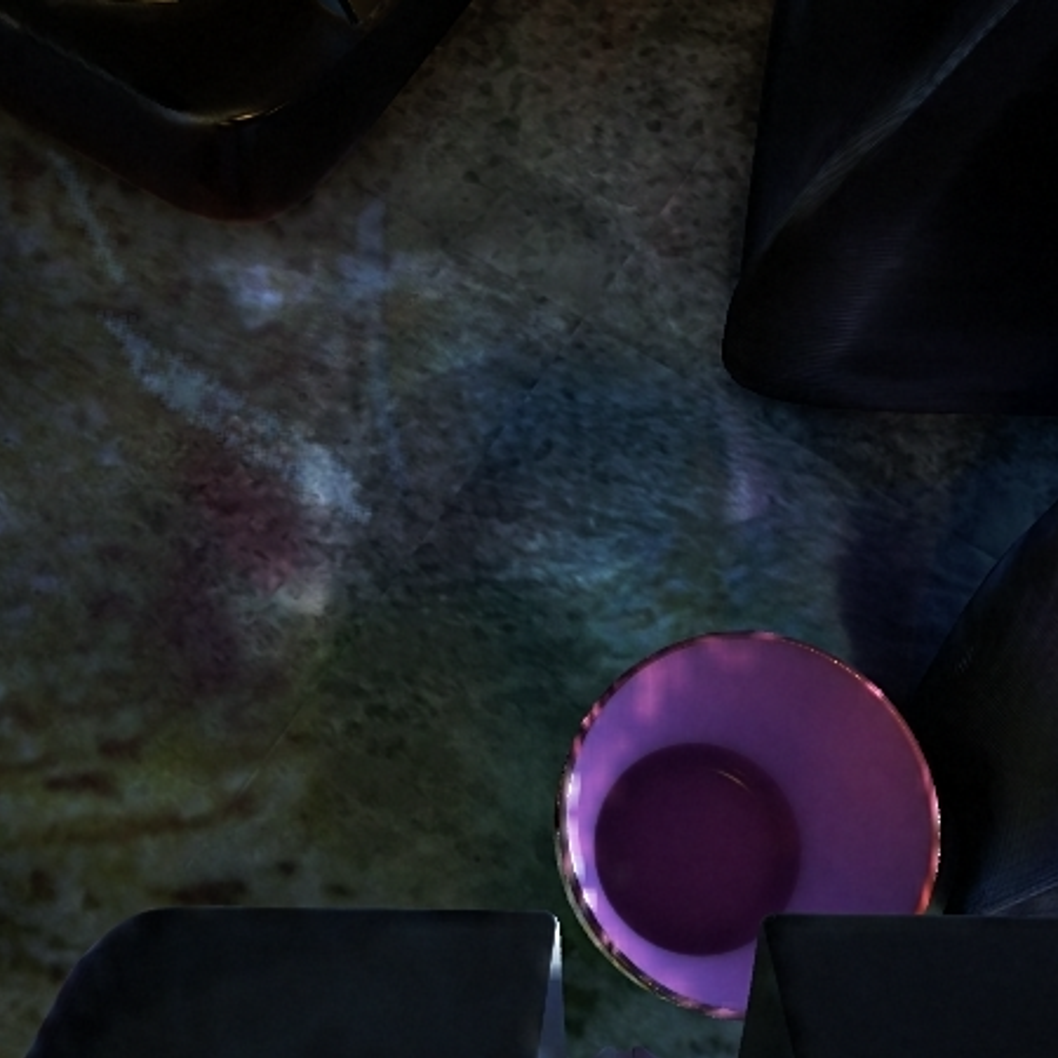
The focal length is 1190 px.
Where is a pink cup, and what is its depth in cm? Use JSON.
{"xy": [661, 760], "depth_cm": 32.0}
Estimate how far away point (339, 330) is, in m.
0.380
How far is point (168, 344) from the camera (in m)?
0.377
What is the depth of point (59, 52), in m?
0.368
